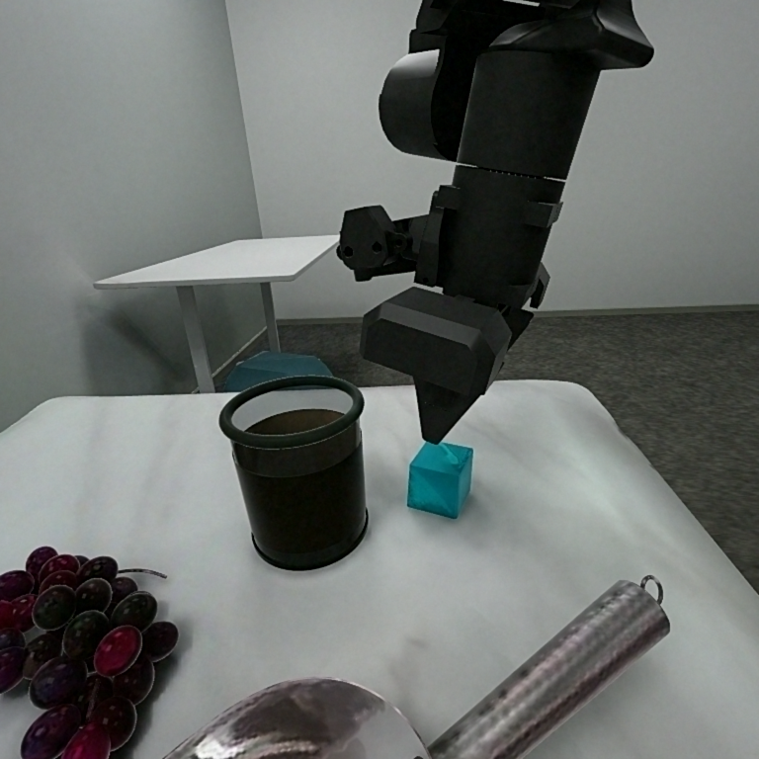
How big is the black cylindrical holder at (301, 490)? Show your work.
True span ~ 12.9 cm
Edge pixels: (281, 378), (335, 562)
Span in the image = sqrt((335 - 281)**2 + (562 - 378)**2) = 192 px
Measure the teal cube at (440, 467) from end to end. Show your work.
True span ~ 5.3 cm
Edge pixels: (432, 512), (446, 442)
Span in the image = sqrt((446 - 432)**2 + (512 - 442)**2) = 71 px
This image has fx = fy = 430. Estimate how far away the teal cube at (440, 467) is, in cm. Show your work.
Depth = focal length * true span / span in the image = 430 * 5.3 / 71 = 32.1 cm
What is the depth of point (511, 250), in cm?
21.5
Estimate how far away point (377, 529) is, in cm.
30.5
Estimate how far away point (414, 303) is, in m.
0.189
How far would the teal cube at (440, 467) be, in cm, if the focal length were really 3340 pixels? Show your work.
Depth = focal length * true span / span in the image = 3340 * 5.3 / 71 = 249.3 cm
